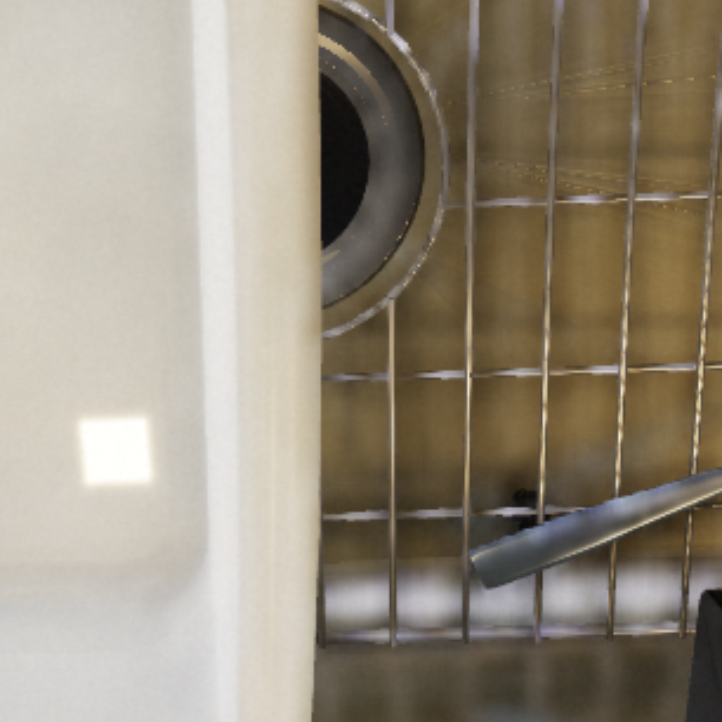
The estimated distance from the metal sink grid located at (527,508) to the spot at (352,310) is 96 mm.
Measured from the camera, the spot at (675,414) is 399 mm away.
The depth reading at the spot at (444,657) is 390 mm.
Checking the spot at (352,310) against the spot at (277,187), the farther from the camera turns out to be the spot at (352,310).
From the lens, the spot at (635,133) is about 341 mm away.
